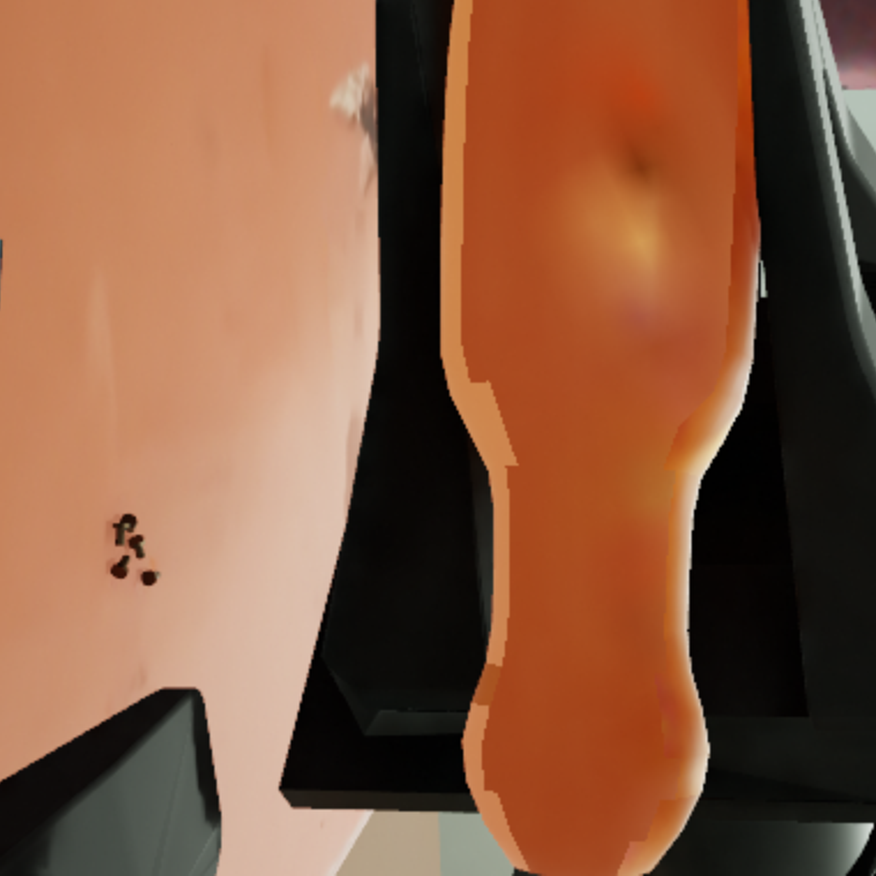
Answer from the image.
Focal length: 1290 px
### In this wrist-cam shot, is the surface at column 397, row 38 on the left or the right side of the fingers? Use a full sentence.
To grasp the surface at column 397, row 38, the jaws have to slide left.

### Need to align with the surface at column 803, row 174: what's my horizontal and vertical correction? I need it in metres. Use a full sentence.
In the plane normal to the approach direction, the tool must move to align with the surface at column 803, row 174 by 0.019 m to the right and 0.034 m up.

### What distance along the pointing axis separates the jaws from the surface at column 642, row 436? I need it in metres. Use a full sentence.
The forward distance from the fingertips along the approach axis to the surface at column 642, row 436 is 0.019 m.

### Up or down from the gripper's aim in the wrist cam: how far to the surface at column 397, row 38? I need it in metres. Use a full sentence.
In the gripper's frame, the surface at column 397, row 38 sits relative to its pointing line, up or down, at 0.043 m up.

### How should I move — left/right, up/down — so the gripper aims at the surface at column 642, row 436? I need it in metres. Use a full sentence.
Before approaching the surface at column 642, row 436, the arm must first move 0.006 m to the right and 0.015 m up.

